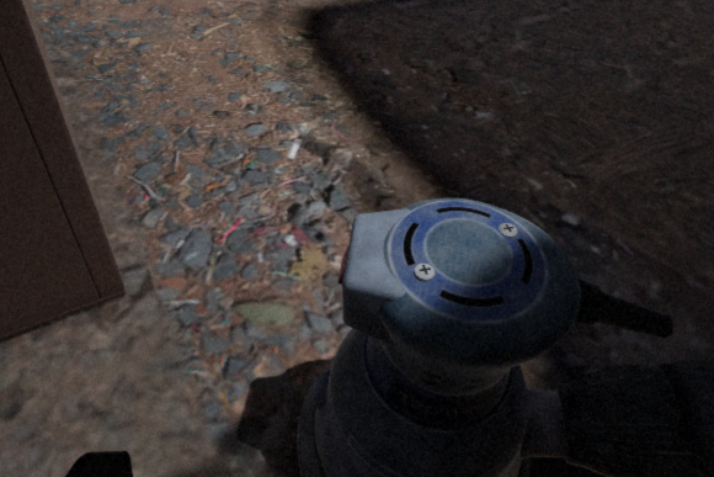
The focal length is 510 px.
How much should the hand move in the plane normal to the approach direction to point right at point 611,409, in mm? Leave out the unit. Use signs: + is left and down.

-105, 87

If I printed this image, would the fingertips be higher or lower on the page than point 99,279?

lower

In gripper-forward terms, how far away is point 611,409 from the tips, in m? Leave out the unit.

0.113

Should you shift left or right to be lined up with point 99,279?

left

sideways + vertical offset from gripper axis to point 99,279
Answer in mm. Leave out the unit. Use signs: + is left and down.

168, 66

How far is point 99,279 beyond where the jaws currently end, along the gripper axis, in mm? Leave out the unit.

200

